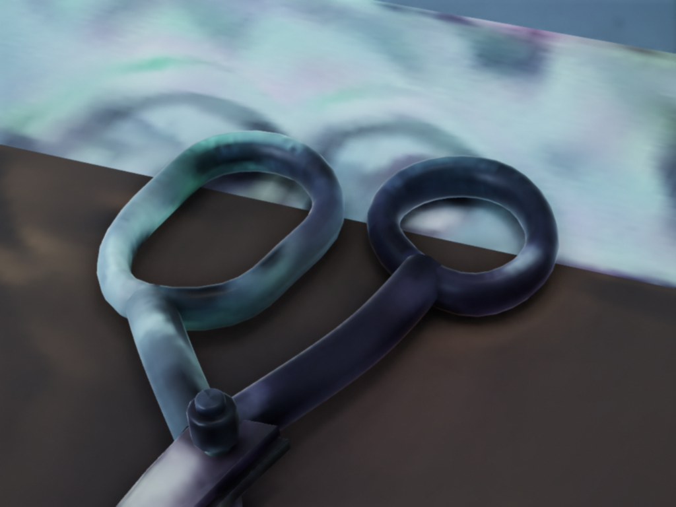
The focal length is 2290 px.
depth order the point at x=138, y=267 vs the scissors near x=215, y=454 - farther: The point at x=138, y=267
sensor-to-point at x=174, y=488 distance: 54.3 cm
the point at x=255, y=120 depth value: 68.0 cm
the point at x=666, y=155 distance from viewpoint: 65.5 cm
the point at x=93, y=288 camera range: 62.9 cm
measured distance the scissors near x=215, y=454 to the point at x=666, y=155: 18.0 cm
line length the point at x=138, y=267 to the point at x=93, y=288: 1.4 cm
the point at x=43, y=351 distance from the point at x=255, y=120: 10.9 cm
